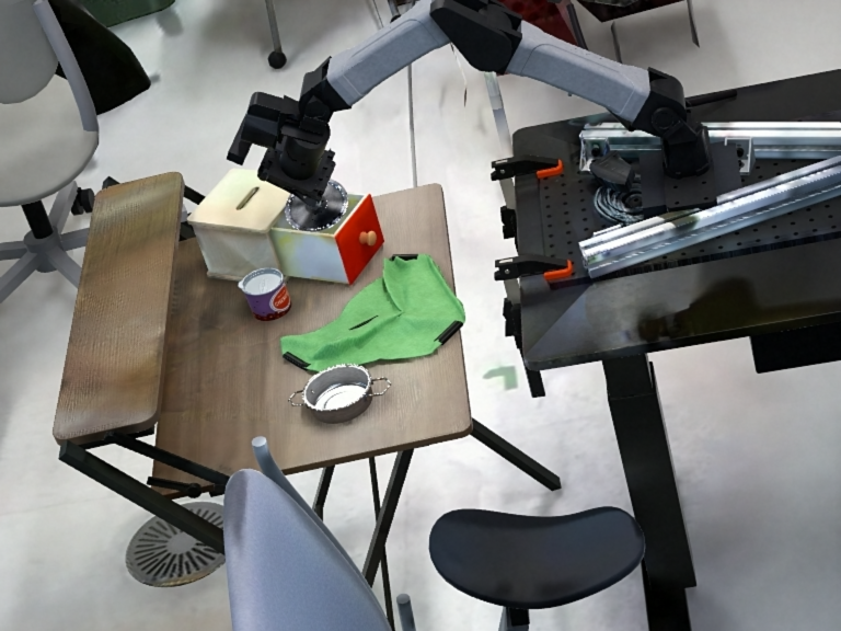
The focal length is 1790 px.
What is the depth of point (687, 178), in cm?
251.0
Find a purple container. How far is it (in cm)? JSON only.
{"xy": [269, 303], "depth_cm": 266.8}
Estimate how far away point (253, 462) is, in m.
2.430
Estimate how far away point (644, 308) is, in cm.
239.4
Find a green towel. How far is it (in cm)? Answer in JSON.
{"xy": [381, 317], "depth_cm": 259.9}
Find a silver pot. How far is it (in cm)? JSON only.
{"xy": [336, 383], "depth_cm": 252.0}
